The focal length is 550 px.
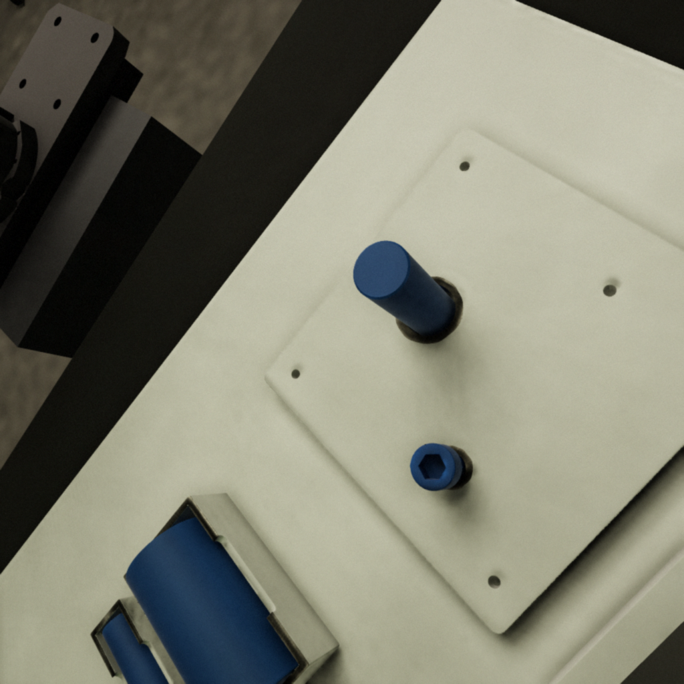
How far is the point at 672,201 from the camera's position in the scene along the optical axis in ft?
0.52

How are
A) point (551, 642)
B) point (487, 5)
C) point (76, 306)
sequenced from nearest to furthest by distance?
point (551, 642)
point (487, 5)
point (76, 306)

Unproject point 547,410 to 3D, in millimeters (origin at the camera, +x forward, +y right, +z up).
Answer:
(154, 58, -19)

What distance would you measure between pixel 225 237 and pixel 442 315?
0.12 metres

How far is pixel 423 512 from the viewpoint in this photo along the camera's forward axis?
163 millimetres

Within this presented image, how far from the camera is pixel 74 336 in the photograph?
0.31 metres

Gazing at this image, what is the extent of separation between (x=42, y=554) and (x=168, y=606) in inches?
4.24

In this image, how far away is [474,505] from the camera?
0.16 m

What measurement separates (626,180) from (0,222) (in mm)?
296

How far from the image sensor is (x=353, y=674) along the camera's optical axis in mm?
171

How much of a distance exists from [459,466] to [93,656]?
6.79 inches

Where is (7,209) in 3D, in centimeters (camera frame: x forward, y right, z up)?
(28.7, -17.5, 6.9)

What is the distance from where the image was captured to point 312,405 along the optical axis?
0.19 m

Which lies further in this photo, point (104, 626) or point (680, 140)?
point (104, 626)

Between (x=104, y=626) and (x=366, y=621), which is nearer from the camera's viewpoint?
(x=366, y=621)

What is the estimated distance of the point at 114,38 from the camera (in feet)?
0.93

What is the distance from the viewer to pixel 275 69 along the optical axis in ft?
0.81

